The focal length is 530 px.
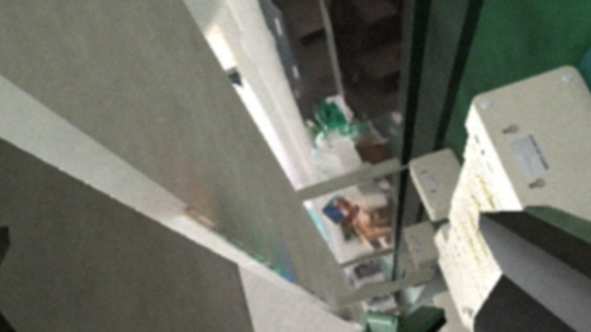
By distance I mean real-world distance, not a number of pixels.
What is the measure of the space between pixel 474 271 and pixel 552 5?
1.169ft

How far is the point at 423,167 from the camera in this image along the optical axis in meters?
1.180

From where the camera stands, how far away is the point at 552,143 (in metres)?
0.468

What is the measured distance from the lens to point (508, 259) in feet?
0.261

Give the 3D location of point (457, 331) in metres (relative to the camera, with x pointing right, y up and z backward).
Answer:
(0.382, -0.389, -1.252)

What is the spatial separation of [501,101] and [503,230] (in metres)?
0.446

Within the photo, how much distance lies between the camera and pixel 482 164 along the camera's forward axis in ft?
1.718

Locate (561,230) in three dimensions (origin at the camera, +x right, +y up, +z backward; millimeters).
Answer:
(38, -9, -76)

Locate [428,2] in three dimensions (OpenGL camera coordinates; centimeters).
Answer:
(24.7, 30.3, -98.4)

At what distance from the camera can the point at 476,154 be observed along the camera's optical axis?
1.755ft

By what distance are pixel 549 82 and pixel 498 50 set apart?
0.276m

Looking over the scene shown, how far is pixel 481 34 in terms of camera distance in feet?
2.589

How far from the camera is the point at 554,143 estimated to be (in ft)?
1.535

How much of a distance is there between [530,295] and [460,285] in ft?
2.765

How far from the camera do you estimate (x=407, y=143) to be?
1.675 metres

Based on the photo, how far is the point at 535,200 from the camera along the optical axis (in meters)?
0.454

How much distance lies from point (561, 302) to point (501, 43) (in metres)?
0.726
